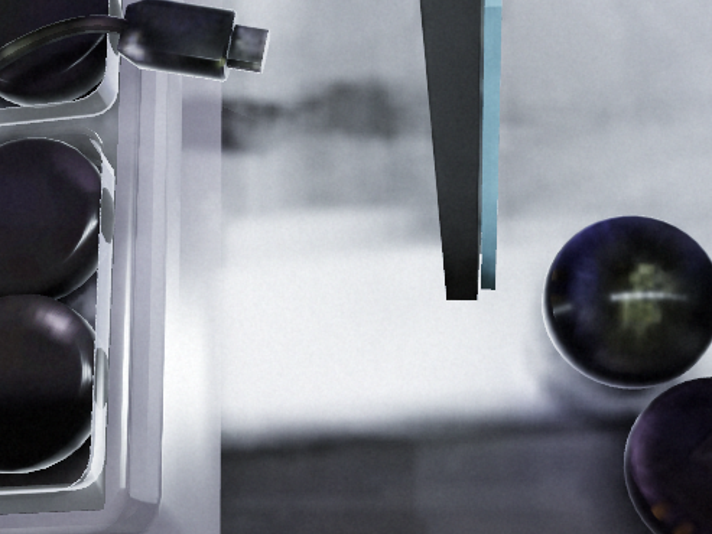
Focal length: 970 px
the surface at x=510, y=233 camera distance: 189 mm
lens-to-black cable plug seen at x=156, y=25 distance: 178 mm
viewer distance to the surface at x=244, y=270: 195 mm
